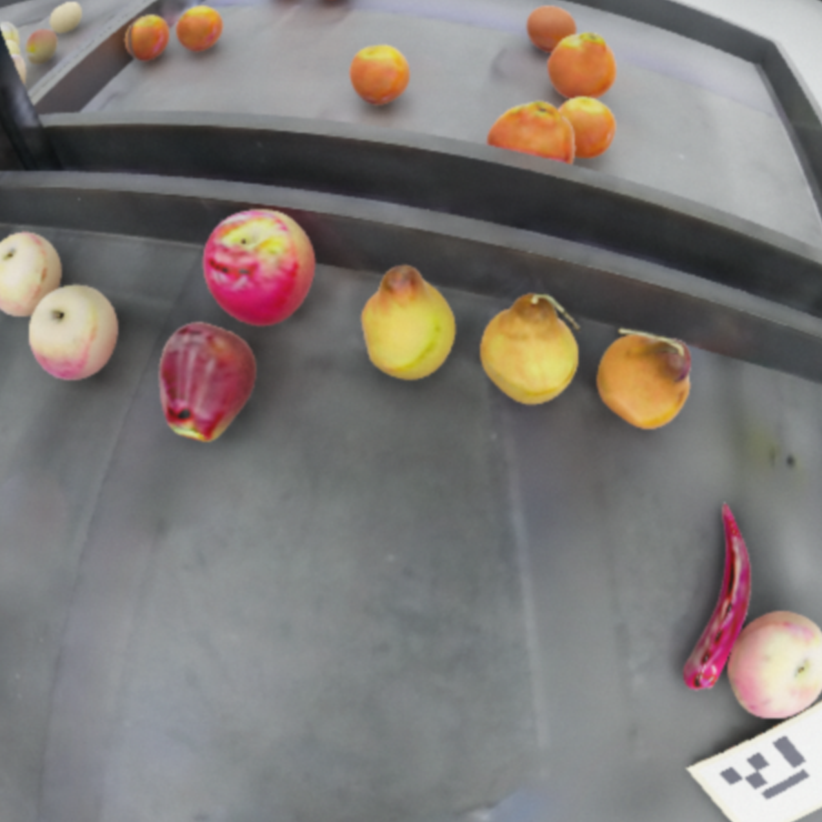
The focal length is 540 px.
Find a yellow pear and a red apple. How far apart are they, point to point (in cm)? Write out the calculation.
Yellow pear: at (410, 346), depth ≈ 39.3 cm
Red apple: at (275, 277), depth ≈ 38.3 cm
Difference in the image plane ≈ 11.7 cm
Depth difference = 39.3 - 38.3 = 1.0 cm
Distance = √(difference in the image plane² + depth difference²) = √(11.7² + 1.0²) = 11.7 cm
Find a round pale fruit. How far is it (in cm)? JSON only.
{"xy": [784, 644], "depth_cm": 30.6}
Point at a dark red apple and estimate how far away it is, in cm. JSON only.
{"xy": [222, 371], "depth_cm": 35.4}
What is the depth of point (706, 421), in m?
0.458
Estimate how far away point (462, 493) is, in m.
0.404
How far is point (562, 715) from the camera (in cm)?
33.8
